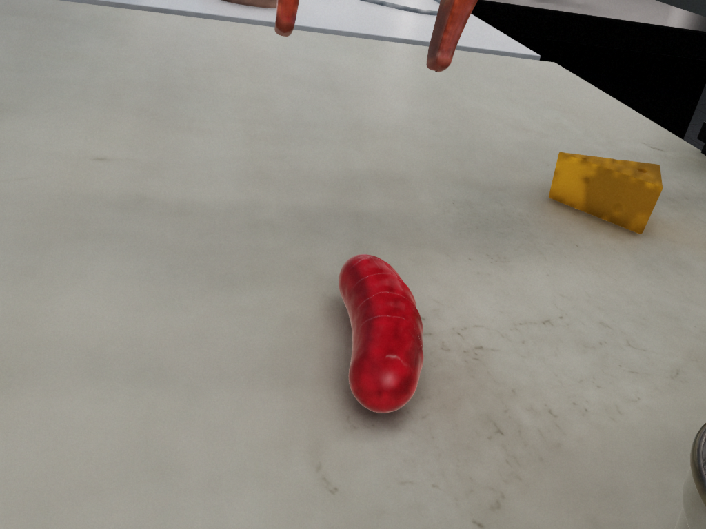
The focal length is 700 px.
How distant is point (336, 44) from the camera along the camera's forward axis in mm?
821

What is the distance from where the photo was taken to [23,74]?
546 mm

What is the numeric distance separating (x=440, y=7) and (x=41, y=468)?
0.864ft

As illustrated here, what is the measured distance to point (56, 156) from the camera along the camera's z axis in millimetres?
422

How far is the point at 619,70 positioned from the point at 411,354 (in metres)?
1.608

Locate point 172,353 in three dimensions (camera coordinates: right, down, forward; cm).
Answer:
(-7.1, 3.5, 27.7)

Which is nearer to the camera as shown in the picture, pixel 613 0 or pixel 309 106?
pixel 309 106

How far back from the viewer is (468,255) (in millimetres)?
394

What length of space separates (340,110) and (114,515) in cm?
44.3

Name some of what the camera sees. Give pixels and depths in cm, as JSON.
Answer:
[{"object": "yellow cheese", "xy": [627, 193], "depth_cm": 45.5}, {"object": "red sausage", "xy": [372, 324], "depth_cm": 27.0}]

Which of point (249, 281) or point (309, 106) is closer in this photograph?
point (249, 281)

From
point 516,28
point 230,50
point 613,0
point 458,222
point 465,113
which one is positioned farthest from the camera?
point 613,0

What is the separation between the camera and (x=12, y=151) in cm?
41.9

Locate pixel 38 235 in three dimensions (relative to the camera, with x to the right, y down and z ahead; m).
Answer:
(-0.152, -0.014, 0.339)

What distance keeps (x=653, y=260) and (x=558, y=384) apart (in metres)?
0.168

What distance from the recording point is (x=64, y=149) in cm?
43.3

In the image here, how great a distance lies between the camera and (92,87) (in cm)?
54.4

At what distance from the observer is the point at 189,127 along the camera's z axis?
0.501 meters
